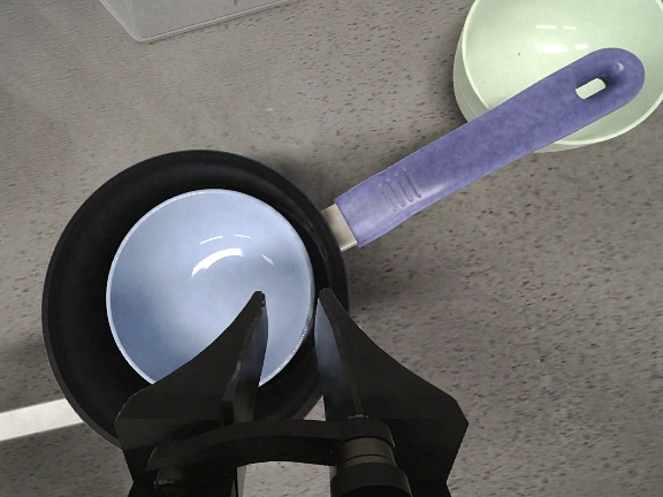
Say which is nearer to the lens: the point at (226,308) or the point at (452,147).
The point at (452,147).
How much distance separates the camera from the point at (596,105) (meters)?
About 0.153 m.
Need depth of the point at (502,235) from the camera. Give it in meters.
About 0.248 m.
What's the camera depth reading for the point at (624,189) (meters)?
About 0.257 m.
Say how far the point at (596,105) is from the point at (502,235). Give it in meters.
About 0.112 m.
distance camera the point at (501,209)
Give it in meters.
About 0.250 m.
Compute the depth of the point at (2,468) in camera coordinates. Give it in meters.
About 0.209 m.
